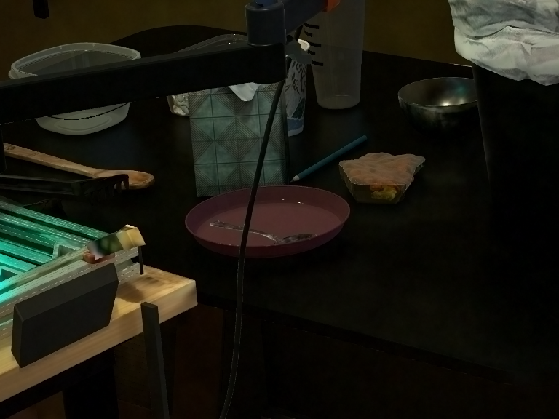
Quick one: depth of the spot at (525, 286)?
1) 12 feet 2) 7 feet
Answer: 2
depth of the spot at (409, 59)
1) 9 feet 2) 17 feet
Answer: 1
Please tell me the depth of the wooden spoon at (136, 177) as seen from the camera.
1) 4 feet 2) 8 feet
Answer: 2
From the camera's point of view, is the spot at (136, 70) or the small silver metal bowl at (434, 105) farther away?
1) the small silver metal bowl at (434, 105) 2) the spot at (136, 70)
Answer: 1
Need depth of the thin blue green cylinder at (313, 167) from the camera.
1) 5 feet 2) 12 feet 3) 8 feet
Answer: 3
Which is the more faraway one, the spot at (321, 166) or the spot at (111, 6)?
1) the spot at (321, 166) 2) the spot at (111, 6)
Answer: 2
